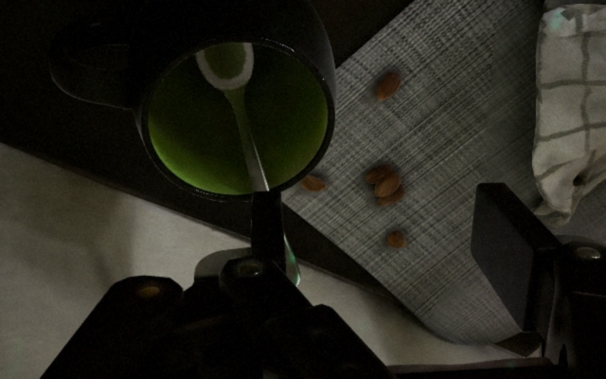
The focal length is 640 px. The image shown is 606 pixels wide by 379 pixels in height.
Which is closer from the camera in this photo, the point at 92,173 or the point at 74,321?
the point at 74,321

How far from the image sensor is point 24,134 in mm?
396

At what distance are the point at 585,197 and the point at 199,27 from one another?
1.212 feet

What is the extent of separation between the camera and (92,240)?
0.386 metres

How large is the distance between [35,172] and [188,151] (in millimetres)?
119

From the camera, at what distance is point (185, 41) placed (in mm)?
265

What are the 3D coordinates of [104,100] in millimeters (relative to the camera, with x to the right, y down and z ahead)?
(-90, -40, 289)

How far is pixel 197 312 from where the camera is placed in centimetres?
11.8

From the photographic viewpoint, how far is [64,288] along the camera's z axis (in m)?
0.347

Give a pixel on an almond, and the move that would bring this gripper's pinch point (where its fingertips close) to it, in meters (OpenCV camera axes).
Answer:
[401, 189], offset (0.051, -0.007, 0.288)

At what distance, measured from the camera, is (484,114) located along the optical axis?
1.448 feet

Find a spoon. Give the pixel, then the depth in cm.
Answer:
[232,68], 34.8 cm

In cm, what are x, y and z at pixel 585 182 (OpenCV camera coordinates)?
(20.8, -0.5, 47.0)

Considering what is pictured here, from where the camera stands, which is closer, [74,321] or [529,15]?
[74,321]

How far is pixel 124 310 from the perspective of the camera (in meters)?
0.110

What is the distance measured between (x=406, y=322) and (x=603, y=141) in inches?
8.88

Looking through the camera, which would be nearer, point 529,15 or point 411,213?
point 529,15

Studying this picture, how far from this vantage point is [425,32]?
39.4 cm
